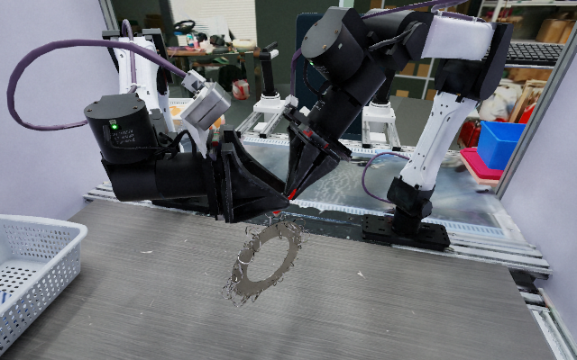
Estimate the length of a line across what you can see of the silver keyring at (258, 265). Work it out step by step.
Physical size ≈ 15.2 cm
Edges: (236, 306), (285, 220)
Size in pixels = √((285 − 236)² + (306 − 220)²) = 99 px
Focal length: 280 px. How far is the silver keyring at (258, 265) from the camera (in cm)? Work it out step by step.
Depth = focal length × physical size ÷ size in pixels = 280 × 15.2 ÷ 99 = 43.0 cm
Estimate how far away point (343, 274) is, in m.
0.62
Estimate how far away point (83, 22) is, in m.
0.80
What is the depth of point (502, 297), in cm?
57.1
